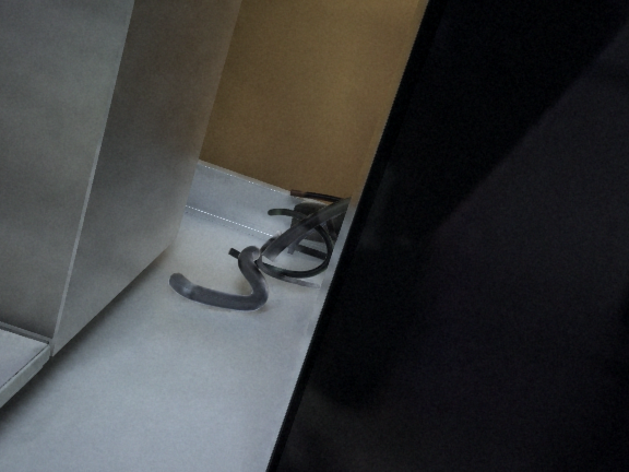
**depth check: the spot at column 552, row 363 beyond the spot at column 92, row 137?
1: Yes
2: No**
2: No

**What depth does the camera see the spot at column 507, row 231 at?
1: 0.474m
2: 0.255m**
2: 0.255m

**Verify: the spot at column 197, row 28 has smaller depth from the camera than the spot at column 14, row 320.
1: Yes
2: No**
2: No

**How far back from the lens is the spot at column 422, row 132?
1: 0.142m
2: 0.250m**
2: 0.250m

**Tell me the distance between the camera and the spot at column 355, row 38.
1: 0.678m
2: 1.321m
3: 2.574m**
1: 0.678m

